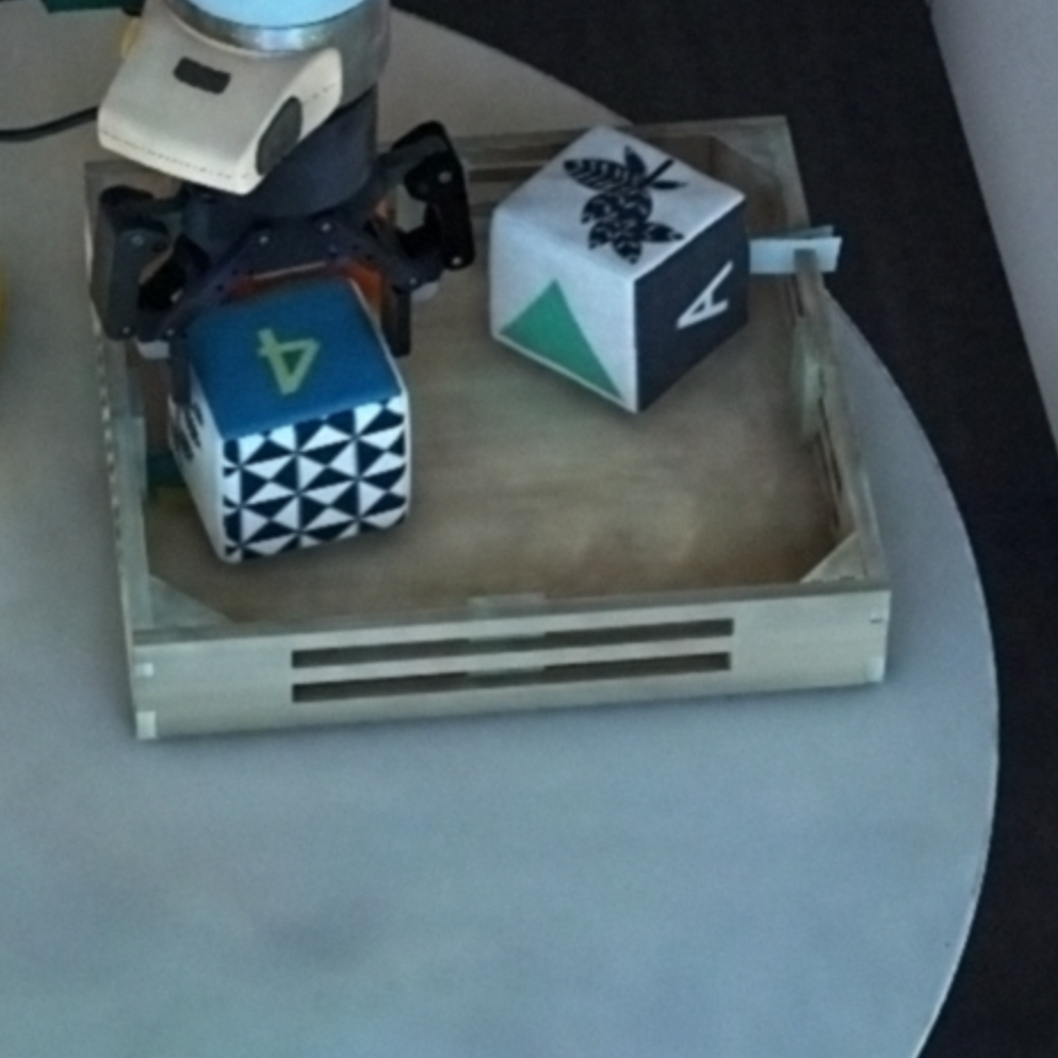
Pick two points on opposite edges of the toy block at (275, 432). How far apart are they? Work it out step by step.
Actual size ≈ 10.3 cm
Edges: (242, 299), (304, 546)
Size in the image = sqrt((304 - 242)^2 + (546 - 299)^2) = 255 px
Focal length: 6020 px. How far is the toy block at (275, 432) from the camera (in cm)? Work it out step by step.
Distance from the camera = focal length * actual size / size in the image = 6020 * 10.3 / 255 = 243.2 cm
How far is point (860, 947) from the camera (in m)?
2.32
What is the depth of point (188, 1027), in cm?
228.6
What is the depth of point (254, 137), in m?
2.23
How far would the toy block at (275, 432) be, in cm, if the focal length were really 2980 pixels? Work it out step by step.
Distance from the camera = focal length * actual size / size in the image = 2980 * 10.3 / 255 = 120.4 cm
